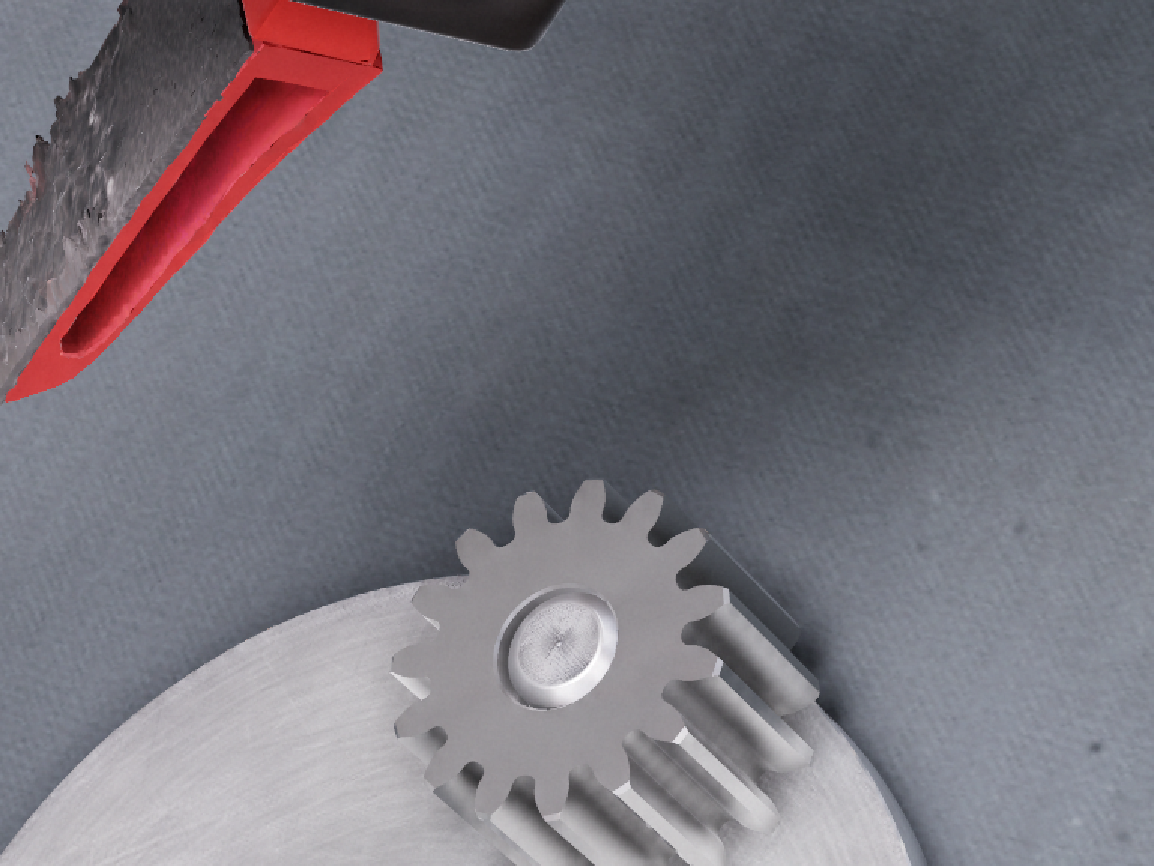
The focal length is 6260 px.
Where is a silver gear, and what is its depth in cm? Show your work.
Location: (702, 770)
Edge pixels: (468, 572), (764, 832)
Size in pixels = √((764 − 468)² + (832 − 572)²) = 394 px
Physical size ≈ 4.4 cm
Depth = focal length × physical size / size in pixels = 6260 × 4.4 / 394 = 69.9 cm
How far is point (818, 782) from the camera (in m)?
0.705
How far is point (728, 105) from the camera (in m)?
0.766
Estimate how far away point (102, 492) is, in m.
0.785
